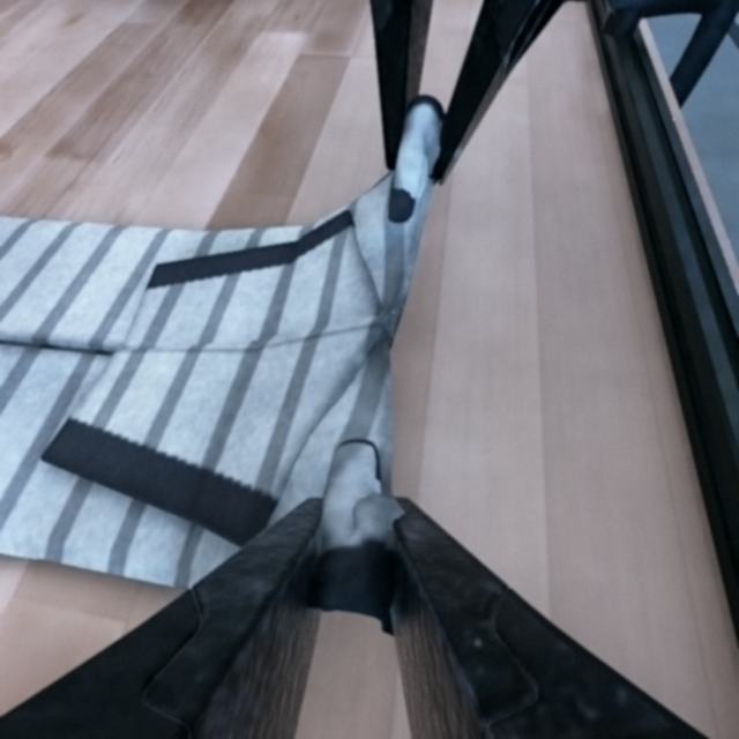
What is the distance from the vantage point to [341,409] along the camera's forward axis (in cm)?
10.6

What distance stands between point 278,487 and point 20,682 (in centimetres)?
10.8

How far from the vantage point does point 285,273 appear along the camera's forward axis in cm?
16.5

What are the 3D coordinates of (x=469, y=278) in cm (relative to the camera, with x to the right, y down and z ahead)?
(4.9, -4.4, 19.1)

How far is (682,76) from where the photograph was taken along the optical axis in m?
0.29

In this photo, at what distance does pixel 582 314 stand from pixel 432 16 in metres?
0.32

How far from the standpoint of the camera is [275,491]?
0.333ft

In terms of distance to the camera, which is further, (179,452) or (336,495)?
(179,452)

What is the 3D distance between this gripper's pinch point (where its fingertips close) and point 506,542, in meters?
0.08

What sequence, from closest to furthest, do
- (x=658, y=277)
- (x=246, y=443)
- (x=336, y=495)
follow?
1. (x=336, y=495)
2. (x=246, y=443)
3. (x=658, y=277)

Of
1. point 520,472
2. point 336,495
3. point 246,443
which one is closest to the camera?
point 336,495

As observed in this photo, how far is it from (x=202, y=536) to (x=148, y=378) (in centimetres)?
6.8

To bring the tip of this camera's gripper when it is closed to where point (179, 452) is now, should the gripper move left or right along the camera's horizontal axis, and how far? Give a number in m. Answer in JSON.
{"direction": "left", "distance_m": 0.060}

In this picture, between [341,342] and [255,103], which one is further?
[255,103]

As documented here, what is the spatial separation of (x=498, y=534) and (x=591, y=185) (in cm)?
20.1

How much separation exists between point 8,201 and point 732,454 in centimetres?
37.4

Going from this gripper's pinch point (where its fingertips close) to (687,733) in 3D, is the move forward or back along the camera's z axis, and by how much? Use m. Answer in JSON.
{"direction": "back", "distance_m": 0.054}

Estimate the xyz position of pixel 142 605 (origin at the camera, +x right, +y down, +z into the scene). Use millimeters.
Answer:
(-75, 78, 129)

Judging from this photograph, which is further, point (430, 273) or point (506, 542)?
point (430, 273)

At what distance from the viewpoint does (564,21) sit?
1.054 ft

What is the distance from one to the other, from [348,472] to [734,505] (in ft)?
0.44

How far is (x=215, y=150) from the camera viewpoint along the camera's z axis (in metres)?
0.25

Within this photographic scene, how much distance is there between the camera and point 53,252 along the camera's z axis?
19.7 centimetres

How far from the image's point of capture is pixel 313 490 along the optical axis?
93 millimetres

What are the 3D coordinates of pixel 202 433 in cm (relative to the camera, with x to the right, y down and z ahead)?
(-5.5, 2.1, 12.9)

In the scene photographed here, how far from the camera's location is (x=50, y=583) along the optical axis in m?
0.13

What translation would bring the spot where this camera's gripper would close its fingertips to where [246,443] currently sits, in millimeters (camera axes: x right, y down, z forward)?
(-35, -10, 35)
